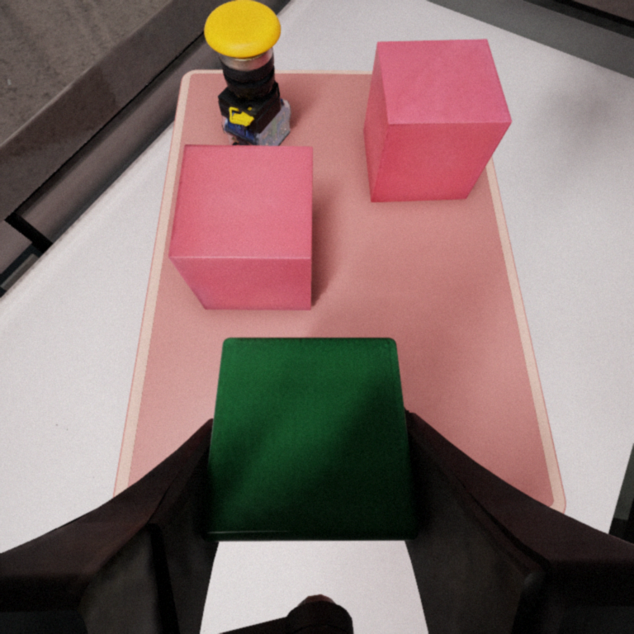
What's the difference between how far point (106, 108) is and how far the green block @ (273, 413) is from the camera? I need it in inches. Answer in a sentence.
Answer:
It's 8.5 inches deeper.
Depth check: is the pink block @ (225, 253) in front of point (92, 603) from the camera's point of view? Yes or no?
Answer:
No
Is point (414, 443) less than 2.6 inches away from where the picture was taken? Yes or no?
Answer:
No
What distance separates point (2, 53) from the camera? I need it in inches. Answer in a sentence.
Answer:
Its depth is about 11.4 inches.
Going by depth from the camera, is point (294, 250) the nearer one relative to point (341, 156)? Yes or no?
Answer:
Yes
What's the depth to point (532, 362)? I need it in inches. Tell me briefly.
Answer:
8.0 inches, roughly.
